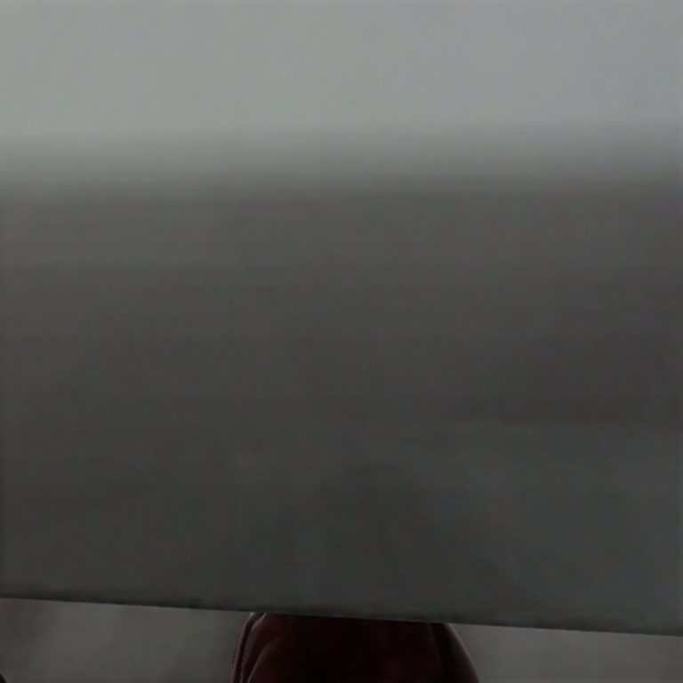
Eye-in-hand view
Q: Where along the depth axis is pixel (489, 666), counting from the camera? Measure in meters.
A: Roughly 0.155 m from the viewpoint.
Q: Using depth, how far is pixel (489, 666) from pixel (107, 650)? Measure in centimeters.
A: Roughly 13.8 cm.
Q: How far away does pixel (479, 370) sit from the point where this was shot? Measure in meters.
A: Somewhere near 0.020 m.
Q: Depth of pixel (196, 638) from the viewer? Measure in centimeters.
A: The camera is 16.4 cm from pixel (196, 638).
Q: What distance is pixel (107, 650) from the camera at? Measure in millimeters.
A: 165 mm or so.
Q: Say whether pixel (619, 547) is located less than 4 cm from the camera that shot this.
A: yep
